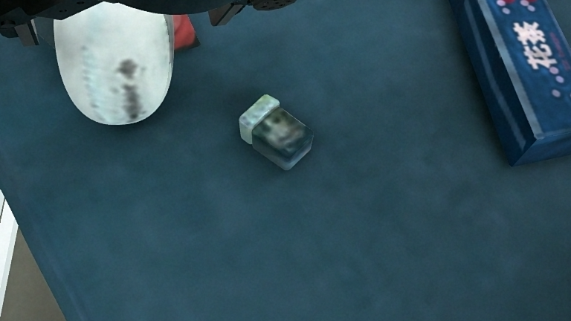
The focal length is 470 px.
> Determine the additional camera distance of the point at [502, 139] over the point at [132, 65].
around 51 millimetres
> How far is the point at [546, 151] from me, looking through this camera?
around 282 millimetres
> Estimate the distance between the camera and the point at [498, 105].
around 295 millimetres
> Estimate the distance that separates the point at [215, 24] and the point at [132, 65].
around 48 millimetres
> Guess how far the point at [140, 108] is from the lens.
around 273 millimetres
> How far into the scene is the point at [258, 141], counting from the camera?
around 279 millimetres
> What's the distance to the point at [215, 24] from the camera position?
around 250 millimetres
